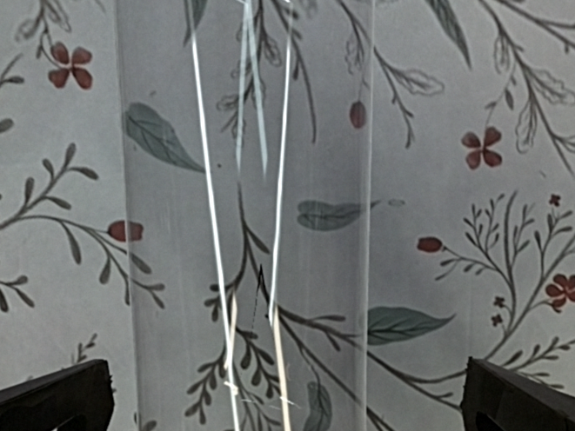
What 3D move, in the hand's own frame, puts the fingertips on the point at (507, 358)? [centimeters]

Move the gripper 7.5 centimeters to the right, 2.3 centimeters down and 4.8 centimeters forward.

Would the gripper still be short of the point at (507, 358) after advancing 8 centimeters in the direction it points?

Nope

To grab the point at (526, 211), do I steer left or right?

Right, I think.

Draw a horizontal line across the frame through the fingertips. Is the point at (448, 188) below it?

Nope.

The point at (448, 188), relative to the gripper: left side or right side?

Confirmed: right.

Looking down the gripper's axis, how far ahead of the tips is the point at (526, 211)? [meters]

0.050 meters forward.

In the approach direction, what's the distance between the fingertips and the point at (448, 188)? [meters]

0.050 meters.

